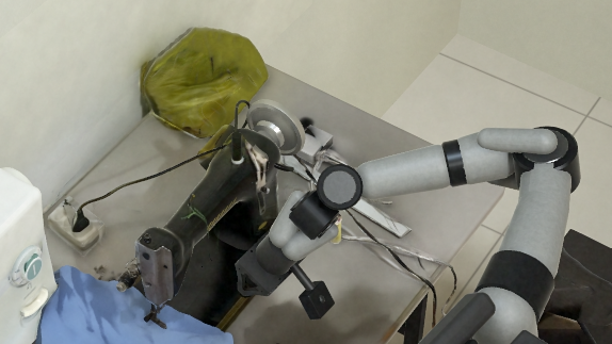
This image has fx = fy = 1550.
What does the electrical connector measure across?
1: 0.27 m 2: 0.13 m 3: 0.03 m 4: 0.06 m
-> 4
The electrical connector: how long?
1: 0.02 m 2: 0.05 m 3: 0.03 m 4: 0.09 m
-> 4
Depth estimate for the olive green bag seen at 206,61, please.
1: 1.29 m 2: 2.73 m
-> 2
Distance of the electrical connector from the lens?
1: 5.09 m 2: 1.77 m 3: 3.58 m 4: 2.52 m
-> 4
